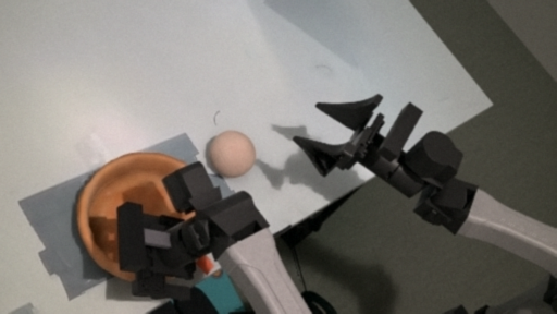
> the depth at the pale pinkish sphere located at 235,154?
(A) 0.74m
(B) 1.12m
B
> the depth at the surface at 424,274?
(A) 2.18m
(B) 1.09m
A
> the depth at the surface at 495,184?
(A) 2.50m
(B) 1.29m
A
> the depth at the surface at 477,178?
(A) 1.32m
(B) 2.48m
B
> the depth at the surface at 519,192?
(A) 4.99m
(B) 2.53m
B
> the depth at the surface at 460,227?
(A) 1.40m
(B) 0.96m
B
> is the camera less than 0.9m away from the surface at 218,297
(A) Yes
(B) No
B
